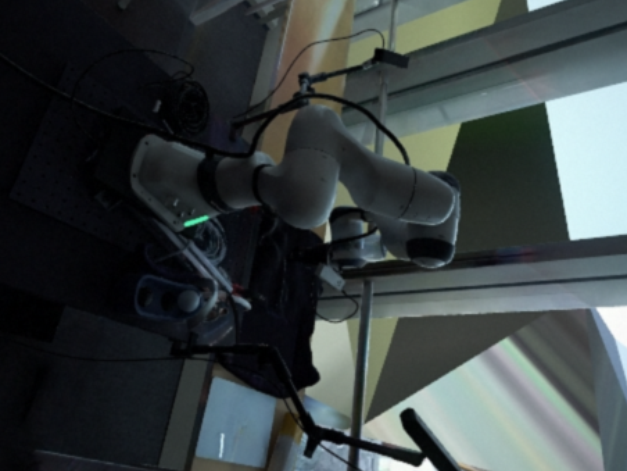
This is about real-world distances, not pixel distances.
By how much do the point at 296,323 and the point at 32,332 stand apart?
2.702ft

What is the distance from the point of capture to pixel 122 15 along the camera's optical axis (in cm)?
209.6

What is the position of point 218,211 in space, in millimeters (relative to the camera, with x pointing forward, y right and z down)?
(1019, -200, -50)

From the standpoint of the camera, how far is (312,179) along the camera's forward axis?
2.765ft

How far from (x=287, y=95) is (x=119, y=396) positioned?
4.297 feet

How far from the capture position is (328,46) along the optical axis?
2182 millimetres

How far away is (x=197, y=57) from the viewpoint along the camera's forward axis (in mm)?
2464

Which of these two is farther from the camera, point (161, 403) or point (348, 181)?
point (161, 403)

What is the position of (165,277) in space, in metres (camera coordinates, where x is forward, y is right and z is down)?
(1.042, -0.315, 0.088)

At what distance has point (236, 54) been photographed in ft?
8.986

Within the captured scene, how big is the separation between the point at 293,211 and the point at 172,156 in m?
0.307

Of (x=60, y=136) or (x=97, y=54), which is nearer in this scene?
(x=60, y=136)

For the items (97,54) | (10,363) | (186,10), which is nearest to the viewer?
(97,54)

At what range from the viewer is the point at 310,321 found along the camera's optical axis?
66.31 inches

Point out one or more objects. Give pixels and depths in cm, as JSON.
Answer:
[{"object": "coiled black cable", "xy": [193, 89], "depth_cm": 119.2}, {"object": "coiled grey cable", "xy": [222, 245], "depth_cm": 123.0}, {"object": "white board", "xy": [250, 434], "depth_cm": 142.8}]

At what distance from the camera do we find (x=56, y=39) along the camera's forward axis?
0.946 m

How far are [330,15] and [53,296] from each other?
186.0 centimetres

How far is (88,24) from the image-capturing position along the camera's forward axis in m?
1.009
